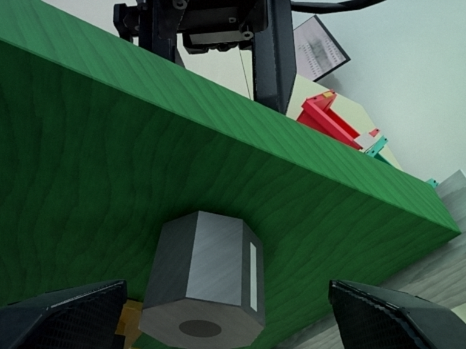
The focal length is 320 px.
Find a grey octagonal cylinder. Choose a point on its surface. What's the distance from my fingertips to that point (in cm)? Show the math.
Where the fingertips would meet: at (227, 288), depth ≈ 7.7 cm
Grey octagonal cylinder: at (189, 273), depth ≈ 6.9 cm
Forward = object depth - fingertip depth = 6.9 - 7.7 = -0.8 cm
Right of the fingertips ≈ -0.8 cm
Down from the fingertips ≈ -0.6 cm
Total distance = sqrt(forward^2 + right^2 + down^2) = sqrt((-0.8)^2 + (-0.8)^2 + (-0.6)^2) = 1.3 cm
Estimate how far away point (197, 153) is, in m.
0.072
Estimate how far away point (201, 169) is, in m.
0.076
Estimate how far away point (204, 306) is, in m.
0.067
